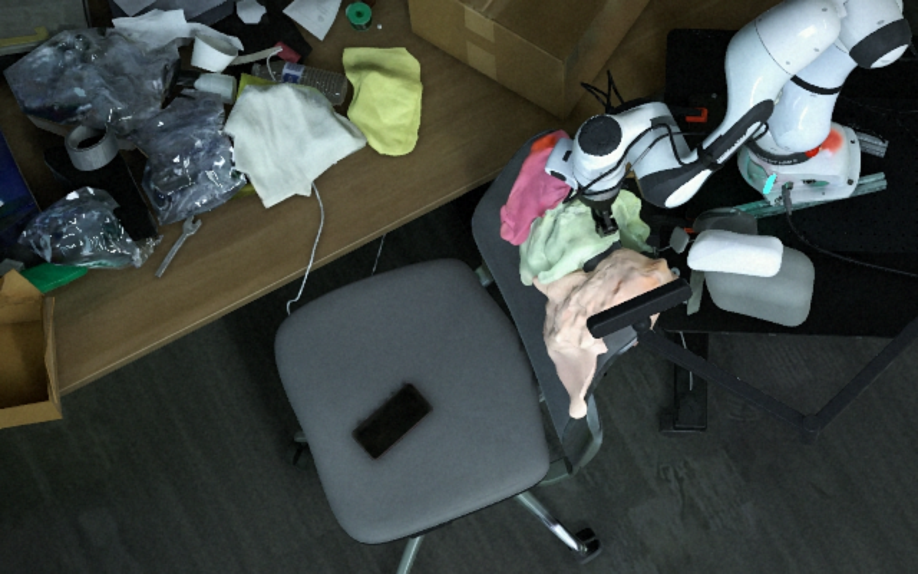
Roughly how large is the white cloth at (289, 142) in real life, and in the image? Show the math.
Physical size ≈ 21.4 cm
Edge pixels: (242, 90), (318, 174)
Size in the image = sqrt((318 - 242)^2 + (174 - 90)^2) = 113 px
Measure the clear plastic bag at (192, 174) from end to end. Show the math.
Physical size ≈ 21.2 cm
Edge pixels: (169, 106), (206, 212)
Size in the image = sqrt((206 - 169)^2 + (212 - 106)^2) = 112 px
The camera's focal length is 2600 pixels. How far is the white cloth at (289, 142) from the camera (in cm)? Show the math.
Distance from the camera = focal length * physical size / size in the image = 2600 * 21.4 / 113 = 492.4 cm
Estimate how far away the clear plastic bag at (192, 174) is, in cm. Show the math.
Distance from the camera = focal length * physical size / size in the image = 2600 * 21.2 / 112 = 492.1 cm
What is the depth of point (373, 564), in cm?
538.9
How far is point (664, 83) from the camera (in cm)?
497.3
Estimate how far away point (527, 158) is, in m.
4.575
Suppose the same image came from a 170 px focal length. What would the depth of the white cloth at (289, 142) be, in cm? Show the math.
Distance from the camera = focal length * physical size / size in the image = 170 * 21.4 / 113 = 32.2 cm
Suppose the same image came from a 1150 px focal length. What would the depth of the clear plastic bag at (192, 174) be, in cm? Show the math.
Distance from the camera = focal length * physical size / size in the image = 1150 * 21.2 / 112 = 217.7 cm
